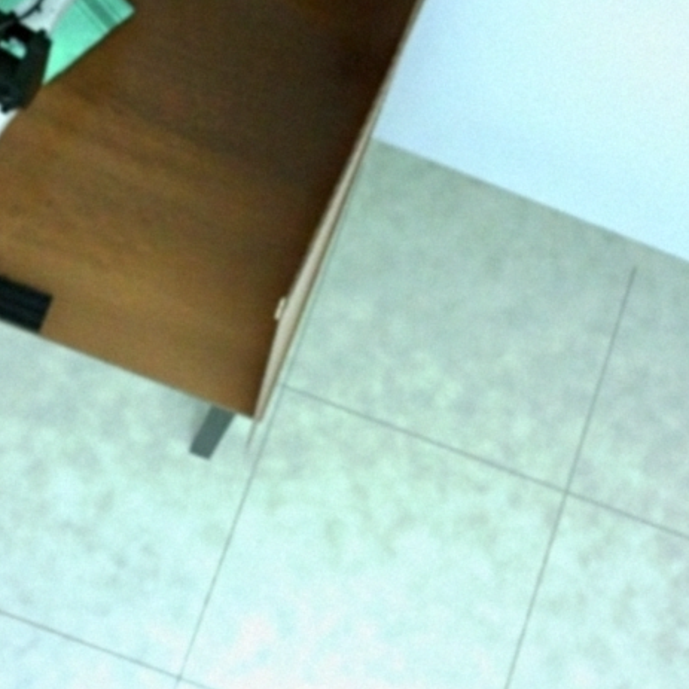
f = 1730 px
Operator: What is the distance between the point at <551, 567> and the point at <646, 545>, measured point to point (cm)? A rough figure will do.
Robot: 20
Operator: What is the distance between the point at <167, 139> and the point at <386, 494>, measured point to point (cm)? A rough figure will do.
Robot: 100
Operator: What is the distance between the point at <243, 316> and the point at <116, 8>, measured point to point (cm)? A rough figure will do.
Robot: 54
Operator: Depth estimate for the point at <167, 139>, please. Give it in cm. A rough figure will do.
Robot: 270
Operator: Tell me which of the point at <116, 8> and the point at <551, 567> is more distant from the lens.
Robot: point at <551, 567>
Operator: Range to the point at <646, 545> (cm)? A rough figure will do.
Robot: 347
